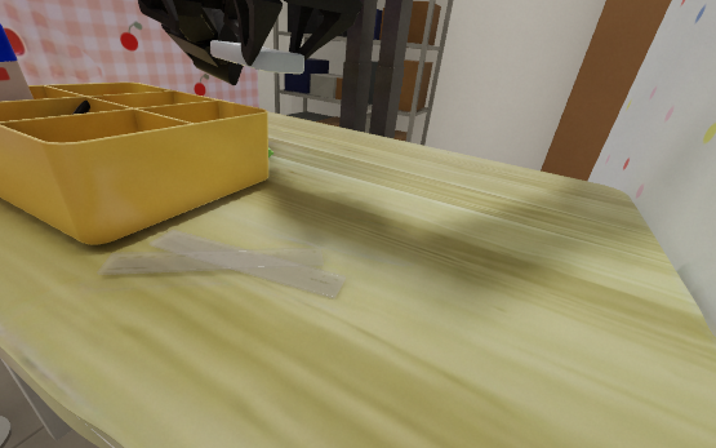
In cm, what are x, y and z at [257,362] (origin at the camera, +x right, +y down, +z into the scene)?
(-5.5, 7.5, 17.6)

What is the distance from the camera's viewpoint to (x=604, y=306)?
0.25 meters

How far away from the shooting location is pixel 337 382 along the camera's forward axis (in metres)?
0.17

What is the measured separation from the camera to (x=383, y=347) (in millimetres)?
193

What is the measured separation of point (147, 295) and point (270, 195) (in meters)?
0.18

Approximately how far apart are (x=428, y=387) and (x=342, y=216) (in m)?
0.20

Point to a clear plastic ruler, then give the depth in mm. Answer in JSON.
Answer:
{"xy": [212, 257], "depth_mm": 247}

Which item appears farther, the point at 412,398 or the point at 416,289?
the point at 416,289

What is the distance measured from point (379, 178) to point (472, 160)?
0.22 m

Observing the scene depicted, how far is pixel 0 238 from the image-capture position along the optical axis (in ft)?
0.82

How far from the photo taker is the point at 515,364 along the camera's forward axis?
0.19m

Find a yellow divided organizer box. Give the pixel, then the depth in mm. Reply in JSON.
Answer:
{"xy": [69, 171], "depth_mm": 221}

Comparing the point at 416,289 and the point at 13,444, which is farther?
the point at 13,444

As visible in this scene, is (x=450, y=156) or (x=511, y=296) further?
(x=450, y=156)

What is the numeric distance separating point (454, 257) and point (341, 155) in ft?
0.98

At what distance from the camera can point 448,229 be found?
13.28 inches

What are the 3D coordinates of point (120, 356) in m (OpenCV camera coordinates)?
(-0.126, 0.071, 0.170)

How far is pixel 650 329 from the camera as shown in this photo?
0.23m

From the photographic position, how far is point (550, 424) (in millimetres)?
162
